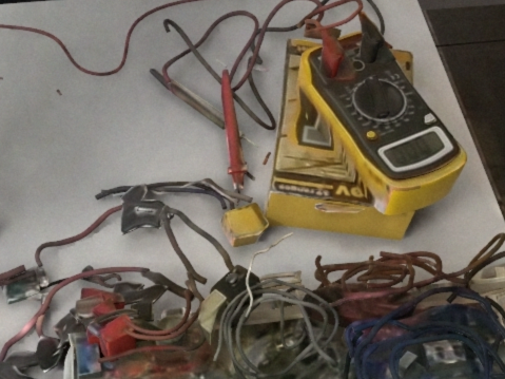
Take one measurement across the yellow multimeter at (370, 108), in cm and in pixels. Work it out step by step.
Real span: about 7.7 cm
Endpoints: (326, 140), (409, 82)
Apparent span = sqrt((409 - 326)^2 + (140 - 82)^2) = 101 px
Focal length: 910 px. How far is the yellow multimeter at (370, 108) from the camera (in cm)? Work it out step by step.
Distance from the camera = focal length * real span / apparent span = 910 * 7.7 / 101 = 69.4 cm
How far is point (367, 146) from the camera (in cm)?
65.6
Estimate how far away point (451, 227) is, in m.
0.723
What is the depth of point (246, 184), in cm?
73.0
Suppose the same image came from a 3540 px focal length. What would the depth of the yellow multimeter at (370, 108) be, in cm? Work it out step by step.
Distance from the camera = focal length * real span / apparent span = 3540 * 7.7 / 101 = 269.9 cm
